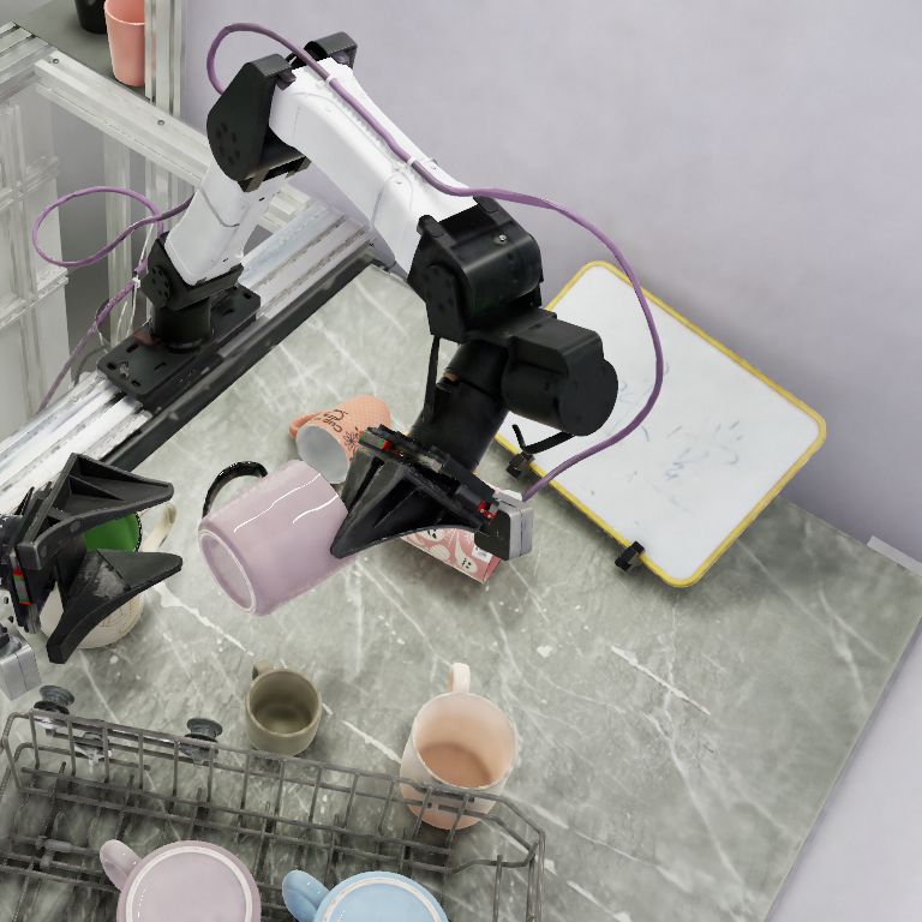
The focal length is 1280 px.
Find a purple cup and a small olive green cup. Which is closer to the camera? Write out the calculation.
Purple cup: at (275, 551), depth: about 88.8 cm
Small olive green cup: at (282, 720), depth: about 112.4 cm
Depths: 88.8 < 112.4
Closer to the camera: purple cup
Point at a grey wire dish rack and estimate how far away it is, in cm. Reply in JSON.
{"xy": [96, 743], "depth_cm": 103.7}
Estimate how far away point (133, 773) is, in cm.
108.7
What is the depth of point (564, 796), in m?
1.111
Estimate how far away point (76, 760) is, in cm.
109.0
